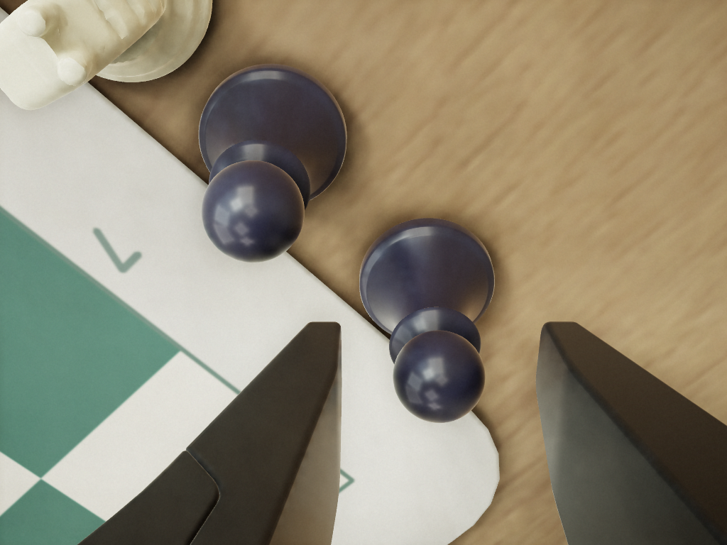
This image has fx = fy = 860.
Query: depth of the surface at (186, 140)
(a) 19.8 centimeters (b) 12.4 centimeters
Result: (b)
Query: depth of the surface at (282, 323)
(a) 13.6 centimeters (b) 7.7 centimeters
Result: (a)
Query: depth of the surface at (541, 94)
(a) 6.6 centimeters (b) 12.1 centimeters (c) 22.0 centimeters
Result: (b)
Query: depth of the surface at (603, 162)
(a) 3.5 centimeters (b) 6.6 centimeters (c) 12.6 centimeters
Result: (c)
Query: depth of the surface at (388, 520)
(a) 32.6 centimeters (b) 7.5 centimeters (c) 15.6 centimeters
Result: (c)
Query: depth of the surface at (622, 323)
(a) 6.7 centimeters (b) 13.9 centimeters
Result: (b)
